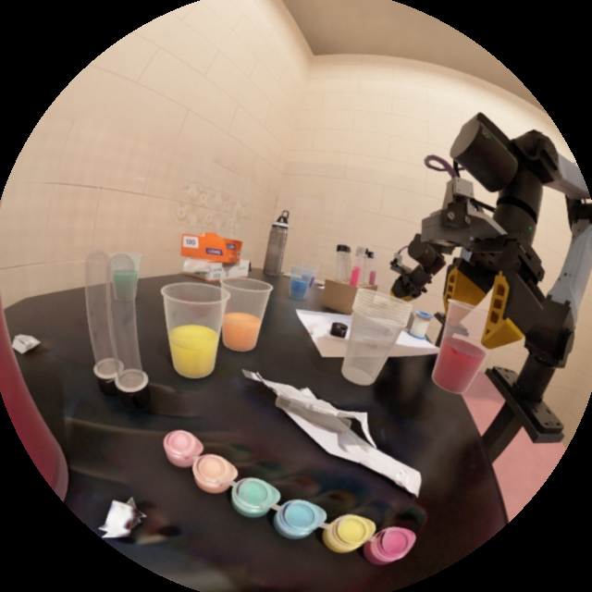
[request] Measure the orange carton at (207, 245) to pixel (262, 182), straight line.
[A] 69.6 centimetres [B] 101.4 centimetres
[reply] A
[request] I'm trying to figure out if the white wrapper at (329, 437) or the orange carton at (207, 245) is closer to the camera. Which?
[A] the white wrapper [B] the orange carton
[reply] A
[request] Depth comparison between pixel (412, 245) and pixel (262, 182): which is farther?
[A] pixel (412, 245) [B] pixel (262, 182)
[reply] B
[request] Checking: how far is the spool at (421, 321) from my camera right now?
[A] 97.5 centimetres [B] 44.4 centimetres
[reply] B
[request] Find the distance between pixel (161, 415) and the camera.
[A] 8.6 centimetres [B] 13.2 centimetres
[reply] B
